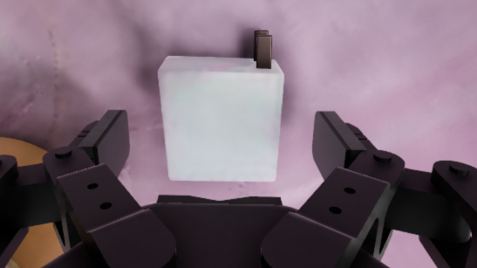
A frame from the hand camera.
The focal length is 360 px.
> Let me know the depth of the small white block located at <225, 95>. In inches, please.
The small white block located at <225, 95> sits about 5.7 inches away.
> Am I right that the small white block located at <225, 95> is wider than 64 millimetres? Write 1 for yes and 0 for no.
0
